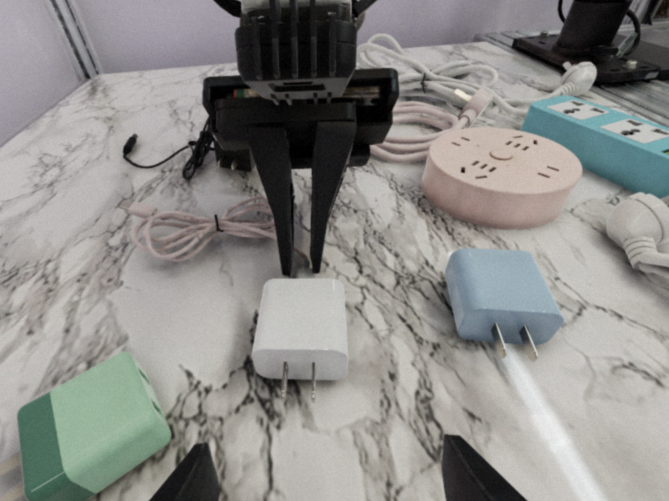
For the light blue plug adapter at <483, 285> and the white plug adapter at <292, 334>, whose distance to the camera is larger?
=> light blue plug adapter
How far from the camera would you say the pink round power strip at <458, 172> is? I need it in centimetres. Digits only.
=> 25.0
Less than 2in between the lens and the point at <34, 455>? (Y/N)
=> N
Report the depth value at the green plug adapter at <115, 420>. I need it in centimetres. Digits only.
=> 12.0
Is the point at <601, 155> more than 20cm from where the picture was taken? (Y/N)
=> Y
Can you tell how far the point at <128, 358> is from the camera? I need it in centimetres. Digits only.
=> 14.0
